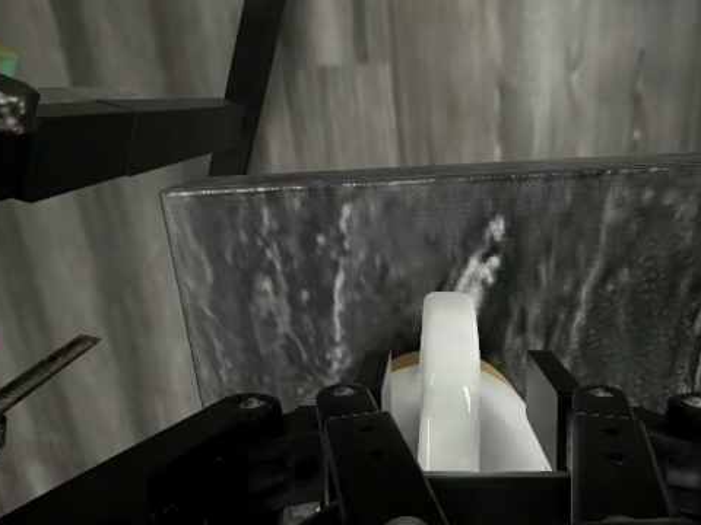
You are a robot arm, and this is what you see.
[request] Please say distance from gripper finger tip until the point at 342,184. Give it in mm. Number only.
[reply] 101
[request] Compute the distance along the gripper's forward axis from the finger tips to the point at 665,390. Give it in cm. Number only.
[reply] 8.5
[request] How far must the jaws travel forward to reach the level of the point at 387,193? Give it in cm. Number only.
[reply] 6.7
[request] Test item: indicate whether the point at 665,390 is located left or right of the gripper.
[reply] right
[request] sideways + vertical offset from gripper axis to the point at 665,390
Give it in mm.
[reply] right 104 and down 34
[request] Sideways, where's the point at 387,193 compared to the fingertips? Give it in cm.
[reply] left 2.6
